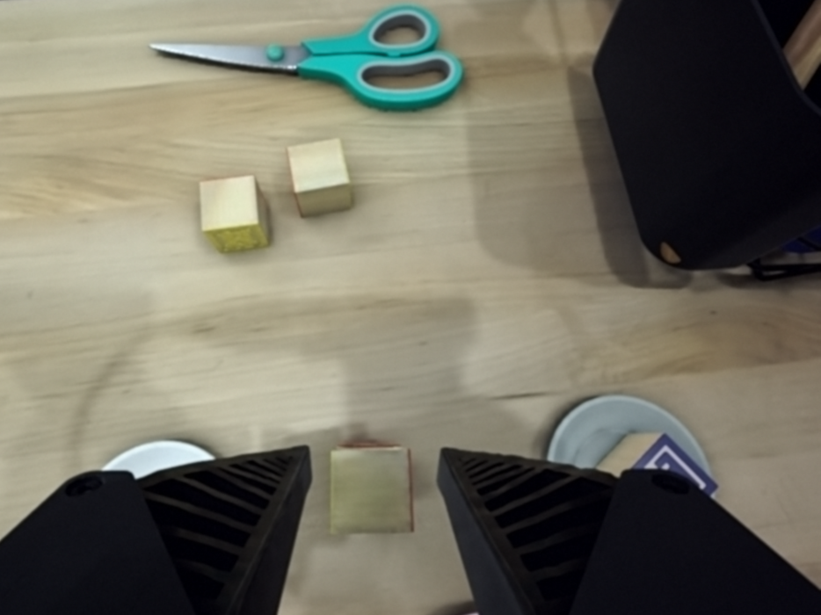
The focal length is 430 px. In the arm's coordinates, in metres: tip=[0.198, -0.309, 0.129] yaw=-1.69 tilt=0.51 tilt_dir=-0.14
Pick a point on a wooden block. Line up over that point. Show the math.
Wooden block: at (320, 186)
Spot straight below the gripper: (372, 443)
Gap right in the picture ≈ -0.028 m
Gap up in the picture ≈ 0.132 m
Picture right, in the arm's axes = (cos(yaw), sin(yaw)) = (cos(-1.69), sin(-1.69)) = (-0.119, -0.993)
Picture up, in the arm's axes = (-sin(yaw), cos(yaw)) = (0.993, -0.119)
Move = gap right × picture right + gap up × picture up = -0.028 × (-0.119, -0.993) + 0.132 × (0.993, -0.119) = (0.134, 0.012) m
Goal = tip + move = (0.198, -0.309) + (0.134, 0.012) = (0.332, -0.297) m
Distance to move = √(0.134² + 0.012²) = 0.135 m
Already lined up (within 0.02 m)? 0.135 ≥ 0.02, so no
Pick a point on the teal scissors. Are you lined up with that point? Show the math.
Teal scissors: at (362, 47)
Spot straight below the gripper: (372, 443)
Gap right in the picture ≈ -0.007 m
Gap up in the picture ≈ 0.248 m
Picture right, in the arm's axes = (cos(yaw), sin(yaw)) = (cos(-1.69), sin(-1.69)) = (-0.119, -0.993)
Picture up, in the arm's axes = (-sin(yaw), cos(yaw)) = (0.993, -0.119)
Move = gap right × picture right + gap up × picture up = -0.007 × (-0.119, -0.993) + 0.248 × (0.993, -0.119) = (0.247, -0.023) m
Goal = tip + move = (0.198, -0.309) + (0.247, -0.023) = (0.445, -0.332) m
Distance to move = √(0.247² + (-0.023)²) = 0.248 m
Lined up (within 0.02 m)? 0.248 ≥ 0.02, so no
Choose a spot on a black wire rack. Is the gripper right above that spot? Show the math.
Black wire rack: at (795, 270)
Spot straight below the gripper: (372, 443)
Gap right in the picture ≈ 0.221 m
Gap up in the picture ≈ 0.087 m
Picture right, in the arm's axes = (cos(yaw), sin(yaw)) = (cos(-1.69), sin(-1.69)) = (-0.119, -0.993)
Picture up, in the arm's axes = (-sin(yaw), cos(yaw)) = (0.993, -0.119)
Move = gap right × picture right + gap up × picture up = 0.221 × (-0.119, -0.993) + 0.087 × (0.993, -0.119) = (0.060, -0.230) m
Goal = tip + move = (0.198, -0.309) + (0.060, -0.230) = (0.258, -0.539) m
Distance to move = √(0.060² + (-0.230)²) = 0.238 m
Lined up (within 0.02 m)? 0.238 ≥ 0.02, so no
